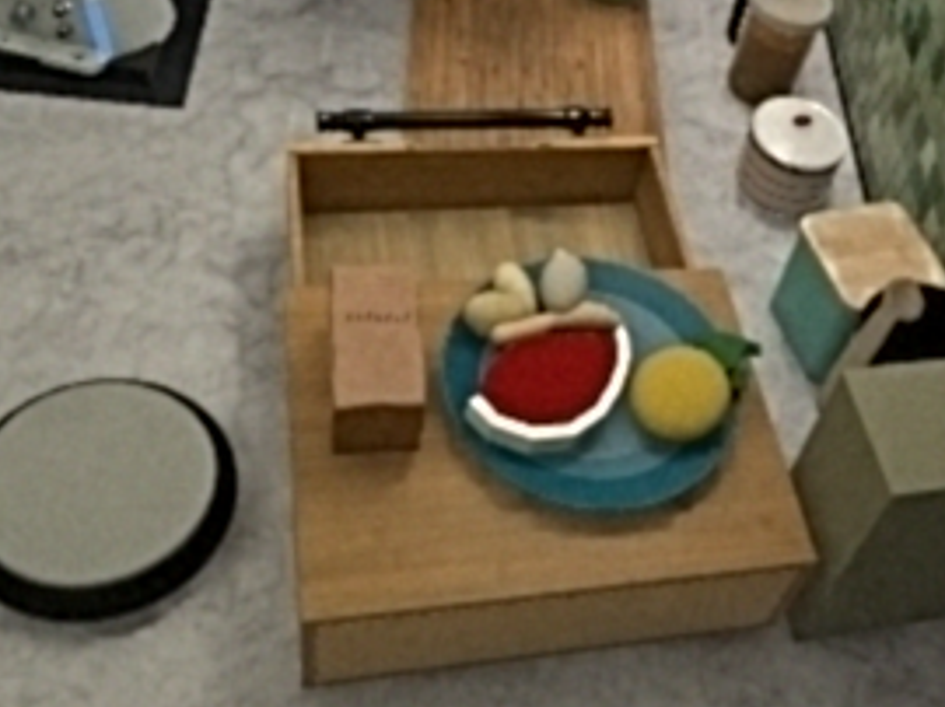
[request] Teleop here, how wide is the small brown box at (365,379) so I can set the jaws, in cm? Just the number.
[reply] 7
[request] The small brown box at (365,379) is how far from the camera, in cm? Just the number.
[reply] 97
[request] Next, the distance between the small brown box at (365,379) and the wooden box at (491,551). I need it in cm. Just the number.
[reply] 16
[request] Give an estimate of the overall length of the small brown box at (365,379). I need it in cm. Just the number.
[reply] 15
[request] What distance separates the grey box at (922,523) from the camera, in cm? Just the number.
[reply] 97
